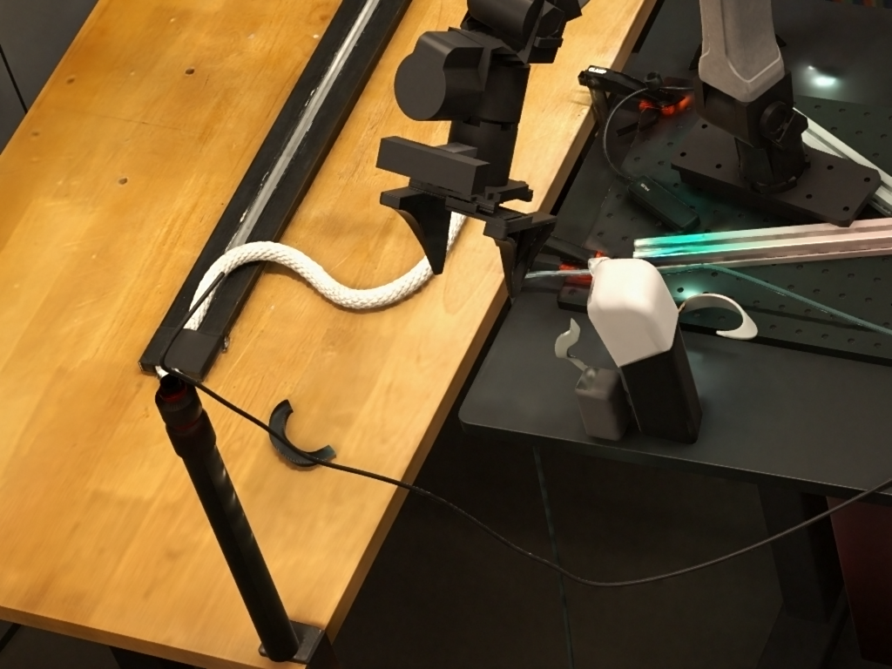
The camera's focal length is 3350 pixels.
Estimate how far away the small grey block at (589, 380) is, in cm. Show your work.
Real size ≈ 3.9 cm
Opposite edges: (575, 386), (615, 371)
Apparent size = √((615 − 575)² + (386 − 371)²) = 43 px
Depth = focal length × real size ÷ apparent size = 3350 × 3.9 ÷ 43 = 303.8 cm
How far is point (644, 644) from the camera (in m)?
3.835
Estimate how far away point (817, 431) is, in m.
3.026
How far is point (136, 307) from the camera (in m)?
3.325
